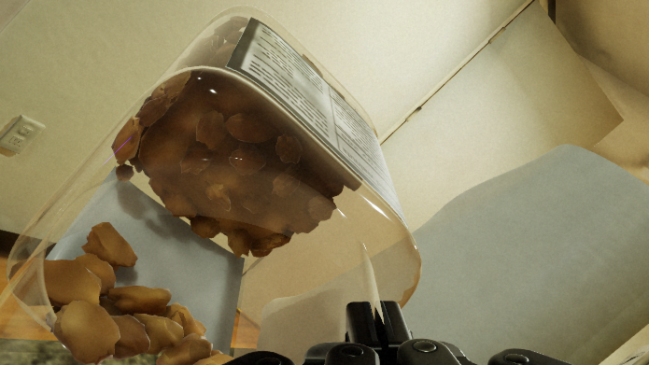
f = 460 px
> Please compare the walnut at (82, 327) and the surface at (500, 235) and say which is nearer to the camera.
the walnut at (82, 327)
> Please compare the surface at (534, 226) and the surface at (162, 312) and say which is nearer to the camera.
the surface at (162, 312)
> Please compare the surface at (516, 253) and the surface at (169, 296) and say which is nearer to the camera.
the surface at (169, 296)
